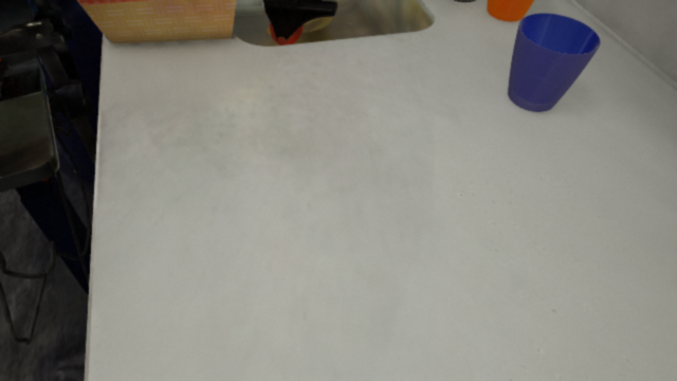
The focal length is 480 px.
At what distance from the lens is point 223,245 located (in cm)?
37.6

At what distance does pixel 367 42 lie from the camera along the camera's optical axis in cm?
58.5

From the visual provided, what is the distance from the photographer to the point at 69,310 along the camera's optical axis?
125.8cm

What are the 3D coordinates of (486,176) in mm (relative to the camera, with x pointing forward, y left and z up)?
(443, -136, 13)

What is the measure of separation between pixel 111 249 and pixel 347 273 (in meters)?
0.181

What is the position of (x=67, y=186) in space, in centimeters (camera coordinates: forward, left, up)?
(153.9, 86.7, 1.2)

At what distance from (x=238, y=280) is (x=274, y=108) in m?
0.203

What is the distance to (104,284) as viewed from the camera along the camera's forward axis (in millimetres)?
347

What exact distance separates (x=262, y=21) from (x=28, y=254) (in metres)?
1.006

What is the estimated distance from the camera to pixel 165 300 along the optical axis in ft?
1.121

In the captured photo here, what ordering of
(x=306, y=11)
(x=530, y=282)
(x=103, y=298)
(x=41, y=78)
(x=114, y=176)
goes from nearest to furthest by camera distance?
(x=103, y=298)
(x=530, y=282)
(x=114, y=176)
(x=41, y=78)
(x=306, y=11)

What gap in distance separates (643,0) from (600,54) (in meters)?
0.077

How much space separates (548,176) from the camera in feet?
1.470

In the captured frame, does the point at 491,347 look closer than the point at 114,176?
Yes

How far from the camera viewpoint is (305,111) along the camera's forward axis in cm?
49.1

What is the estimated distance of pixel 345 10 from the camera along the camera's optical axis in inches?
36.79

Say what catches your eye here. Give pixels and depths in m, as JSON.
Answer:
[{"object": "blue cup", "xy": [540, 59], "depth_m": 0.459}, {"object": "thin black cord", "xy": [6, 311], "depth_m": 0.495}]

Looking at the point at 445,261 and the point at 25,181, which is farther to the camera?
the point at 25,181
